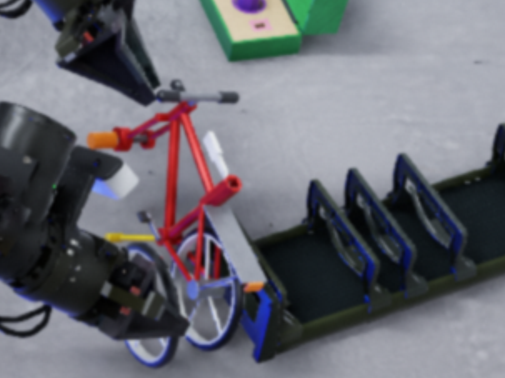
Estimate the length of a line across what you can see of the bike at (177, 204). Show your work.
Physical span ≈ 21.0 cm
Edge pixels: (161, 89), (199, 349)
Span in the image = √((199 − 161)² + (349 − 89)²) = 263 px
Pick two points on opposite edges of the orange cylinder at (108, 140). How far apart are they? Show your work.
Physical span ≈ 2.7 cm
Edge pixels: (87, 140), (120, 140)
Span in the image = 120 − 87 = 33 px
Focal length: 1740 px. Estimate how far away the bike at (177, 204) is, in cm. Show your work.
Distance = focal length × physical span / span in the image = 1740 × 21.0 / 263 = 138.9 cm
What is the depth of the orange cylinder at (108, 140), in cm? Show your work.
Distance = focal length × physical span / span in the image = 1740 × 2.7 / 33 = 142.4 cm
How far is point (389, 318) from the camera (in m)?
1.463
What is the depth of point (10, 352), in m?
1.376
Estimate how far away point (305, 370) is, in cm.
140.9
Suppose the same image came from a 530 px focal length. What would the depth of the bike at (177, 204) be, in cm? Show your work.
Distance = focal length × physical span / span in the image = 530 × 21.0 / 263 = 42.3 cm
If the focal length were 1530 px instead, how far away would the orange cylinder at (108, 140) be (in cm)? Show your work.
Distance = focal length × physical span / span in the image = 1530 × 2.7 / 33 = 125.2 cm
